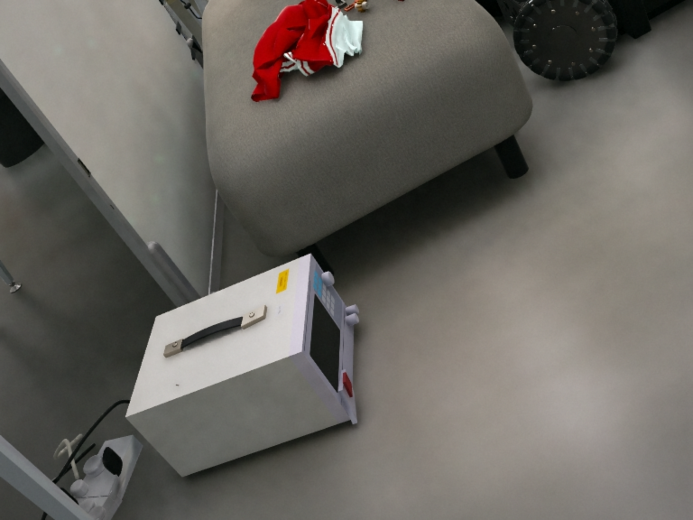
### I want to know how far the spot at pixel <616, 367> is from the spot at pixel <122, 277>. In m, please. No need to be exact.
1.4 m.

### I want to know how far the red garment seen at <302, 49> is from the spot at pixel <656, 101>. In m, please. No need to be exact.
0.7 m.

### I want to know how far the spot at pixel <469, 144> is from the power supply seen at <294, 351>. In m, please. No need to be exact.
0.5 m.

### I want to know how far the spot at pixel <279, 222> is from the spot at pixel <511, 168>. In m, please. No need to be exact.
0.5 m.

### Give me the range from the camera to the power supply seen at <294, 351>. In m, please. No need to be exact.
1.3 m.

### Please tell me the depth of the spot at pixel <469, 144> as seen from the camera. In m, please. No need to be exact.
1.5 m.

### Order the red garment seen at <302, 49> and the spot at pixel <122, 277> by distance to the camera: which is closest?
The red garment seen at <302, 49>.

